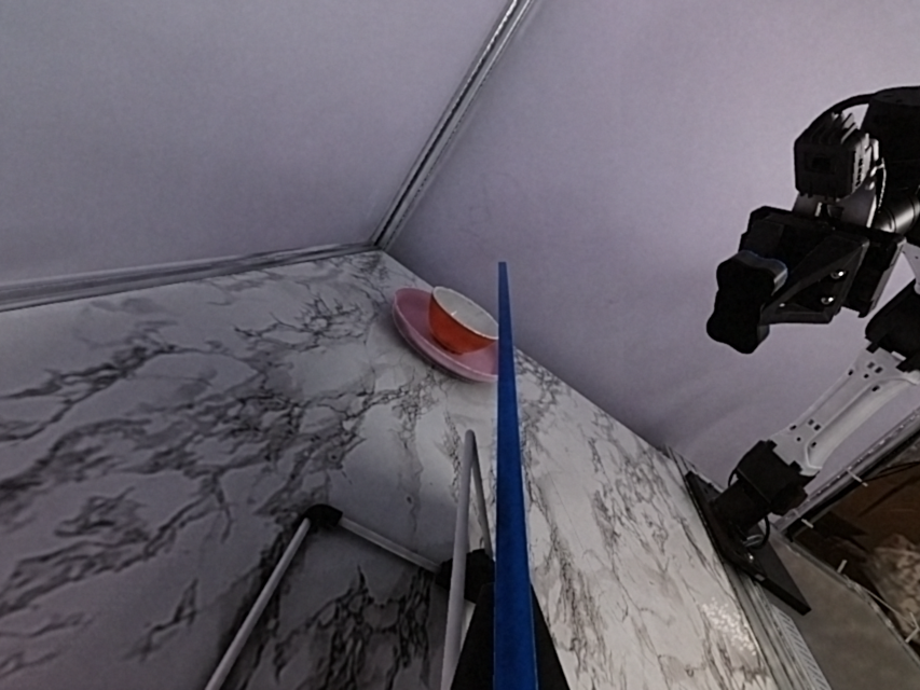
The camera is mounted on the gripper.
### Left or right of the claw is the whiteboard stand at x=463, y=582?
(1) right (2) left
(2)

### Straight-line distance, gripper fingertips to the whiteboard eraser at x=739, y=279?
(1) 46.7 centimeters (2) 28.7 centimeters
(2)

### Let me know the depth of the whiteboard stand at x=463, y=582.
(1) 10.3 centimeters (2) 25.6 centimeters (3) 6.5 centimeters (4) 16.2 centimeters
(4)

